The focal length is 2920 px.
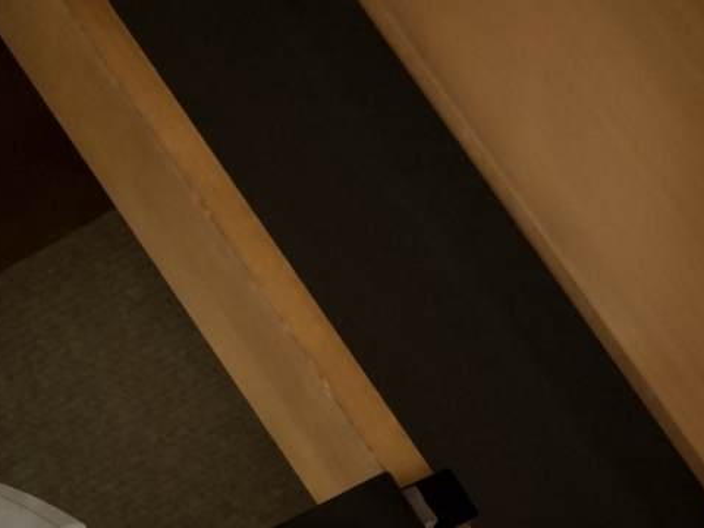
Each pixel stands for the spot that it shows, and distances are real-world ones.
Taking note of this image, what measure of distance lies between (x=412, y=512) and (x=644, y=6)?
0.213m

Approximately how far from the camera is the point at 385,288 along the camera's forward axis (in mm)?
1270

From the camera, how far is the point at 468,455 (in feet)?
4.102

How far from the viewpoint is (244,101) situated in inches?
50.85

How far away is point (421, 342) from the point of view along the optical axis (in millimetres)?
1264

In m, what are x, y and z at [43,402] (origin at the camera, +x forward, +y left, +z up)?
(1.823, 0.193, -0.086)

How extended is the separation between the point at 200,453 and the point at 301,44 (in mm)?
563

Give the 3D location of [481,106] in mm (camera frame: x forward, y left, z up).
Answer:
(1076, -48, 58)

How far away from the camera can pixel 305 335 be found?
42.99 inches

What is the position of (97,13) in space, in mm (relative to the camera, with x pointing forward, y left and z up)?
(1129, 98, 97)

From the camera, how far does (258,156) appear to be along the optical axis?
1285mm

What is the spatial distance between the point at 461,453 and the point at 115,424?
23.70 inches

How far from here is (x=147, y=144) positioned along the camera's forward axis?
113.5 centimetres

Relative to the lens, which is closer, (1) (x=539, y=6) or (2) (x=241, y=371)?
(1) (x=539, y=6)

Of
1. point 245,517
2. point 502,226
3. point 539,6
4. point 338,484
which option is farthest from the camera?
point 245,517

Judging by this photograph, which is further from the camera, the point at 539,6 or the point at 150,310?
the point at 150,310

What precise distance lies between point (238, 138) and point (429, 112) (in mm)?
85

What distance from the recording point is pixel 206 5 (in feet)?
4.278

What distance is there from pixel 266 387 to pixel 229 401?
23.85 inches

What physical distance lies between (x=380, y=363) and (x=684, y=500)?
0.143 meters

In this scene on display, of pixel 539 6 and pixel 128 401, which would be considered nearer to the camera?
pixel 539 6

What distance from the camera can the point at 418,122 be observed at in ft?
4.238

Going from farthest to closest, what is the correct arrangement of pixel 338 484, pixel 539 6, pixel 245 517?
pixel 245 517 → pixel 338 484 → pixel 539 6
